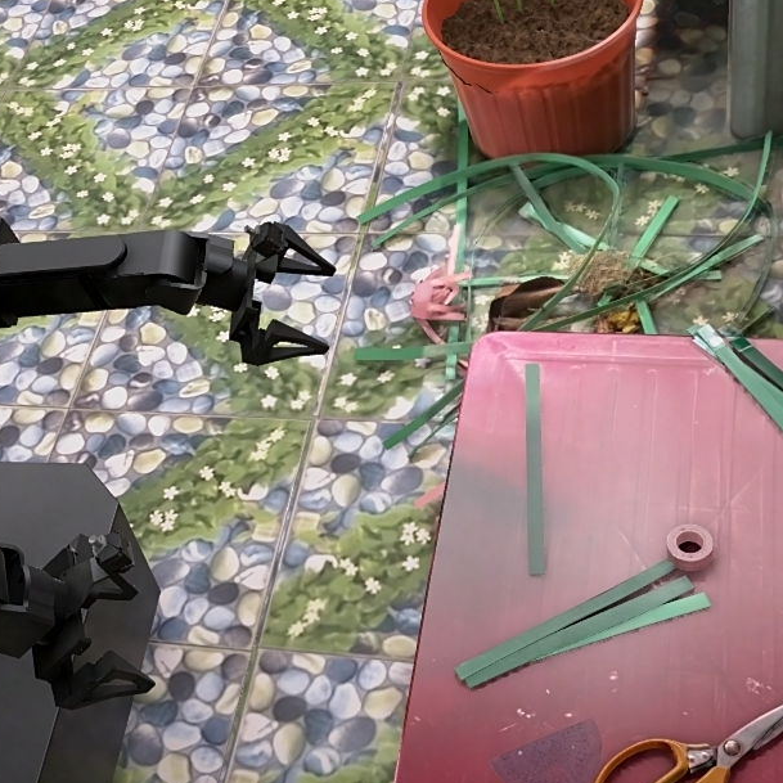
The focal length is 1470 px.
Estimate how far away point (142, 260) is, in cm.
152.6
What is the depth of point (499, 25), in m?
2.415
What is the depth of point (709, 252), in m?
2.249
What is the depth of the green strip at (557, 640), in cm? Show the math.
True size ≈ 22.7 cm
Edges: (465, 682), (690, 582)
Apparent size = √((690 - 465)² + (682 - 582)²) = 246 px
Depth = focal length × true size / apparent size = 1470 × 22.7 / 246 = 135.6 cm
